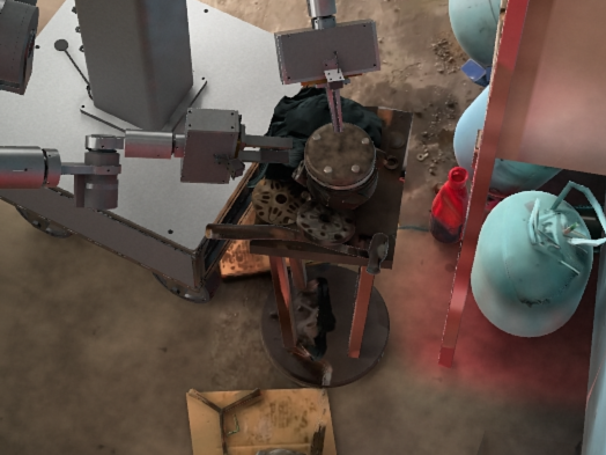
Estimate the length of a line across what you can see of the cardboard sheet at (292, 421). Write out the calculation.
Real span ≈ 21.8 cm
Endpoints: (224, 421), (331, 421)
Span in pixels = 331 - 224 = 107 px
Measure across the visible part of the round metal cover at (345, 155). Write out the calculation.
Real span ≈ 12.1 cm
Endpoints: (304, 155), (375, 155)
Span in pixels = 375 - 304 = 71 px
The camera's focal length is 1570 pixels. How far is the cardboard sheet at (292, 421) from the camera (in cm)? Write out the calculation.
Distance from the camera = focal length · real span / span in pixels = 1570 · 21.8 / 107 = 319.9 cm
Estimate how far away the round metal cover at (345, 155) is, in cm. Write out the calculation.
Distance from the camera = focal length · real span / span in pixels = 1570 · 12.1 / 71 = 267.6 cm
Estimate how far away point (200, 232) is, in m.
2.951
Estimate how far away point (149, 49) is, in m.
2.818
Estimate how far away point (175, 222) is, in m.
2.957
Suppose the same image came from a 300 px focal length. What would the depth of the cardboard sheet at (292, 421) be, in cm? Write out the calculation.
Distance from the camera = focal length · real span / span in pixels = 300 · 21.8 / 107 = 61.1 cm
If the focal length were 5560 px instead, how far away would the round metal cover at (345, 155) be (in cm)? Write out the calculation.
Distance from the camera = focal length · real span / span in pixels = 5560 · 12.1 / 71 = 947.5 cm
